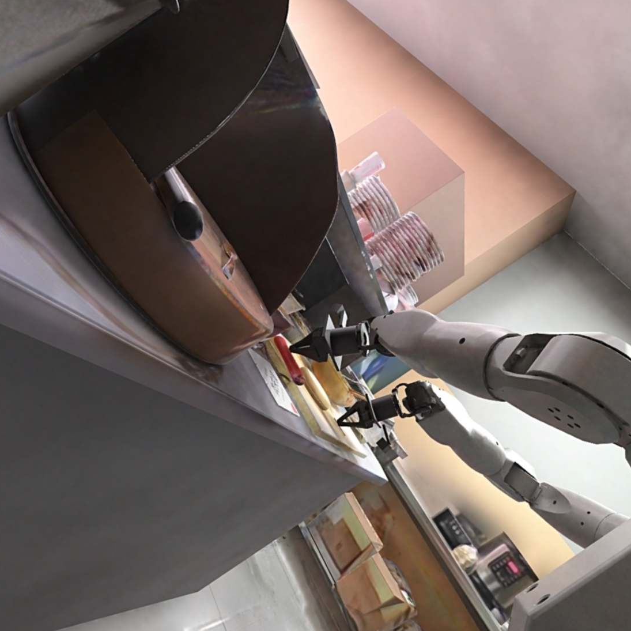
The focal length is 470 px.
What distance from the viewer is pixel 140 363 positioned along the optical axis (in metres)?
0.41

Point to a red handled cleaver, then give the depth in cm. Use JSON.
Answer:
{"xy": [299, 374], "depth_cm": 92.2}

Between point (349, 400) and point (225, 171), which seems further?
point (349, 400)

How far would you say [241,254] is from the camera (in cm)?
75.8

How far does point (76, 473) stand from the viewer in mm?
587

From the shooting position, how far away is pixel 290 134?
0.76 m

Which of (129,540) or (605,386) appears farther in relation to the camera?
(129,540)

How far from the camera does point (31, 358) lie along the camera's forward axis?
1.305ft

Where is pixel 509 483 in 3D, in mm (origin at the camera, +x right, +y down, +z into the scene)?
(534, 460, 1279)

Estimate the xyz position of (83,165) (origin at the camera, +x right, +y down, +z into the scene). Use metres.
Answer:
(-0.201, -0.130, 0.411)

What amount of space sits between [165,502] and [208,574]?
2.845 ft

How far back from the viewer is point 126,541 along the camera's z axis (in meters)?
0.88

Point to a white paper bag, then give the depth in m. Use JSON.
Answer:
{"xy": [271, 376], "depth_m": 0.844}

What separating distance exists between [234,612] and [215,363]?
167.1cm

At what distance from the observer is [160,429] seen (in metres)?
0.61

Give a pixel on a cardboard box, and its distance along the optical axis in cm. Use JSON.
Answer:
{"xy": [372, 595], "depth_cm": 230.5}

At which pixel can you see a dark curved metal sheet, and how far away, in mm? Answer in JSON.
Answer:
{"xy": [225, 103], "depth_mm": 413}

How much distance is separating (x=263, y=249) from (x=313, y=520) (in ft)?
7.49

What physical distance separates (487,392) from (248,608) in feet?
5.73

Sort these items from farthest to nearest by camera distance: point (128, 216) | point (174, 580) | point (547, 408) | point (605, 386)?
1. point (174, 580)
2. point (547, 408)
3. point (605, 386)
4. point (128, 216)

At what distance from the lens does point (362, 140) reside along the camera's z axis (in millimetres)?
2533
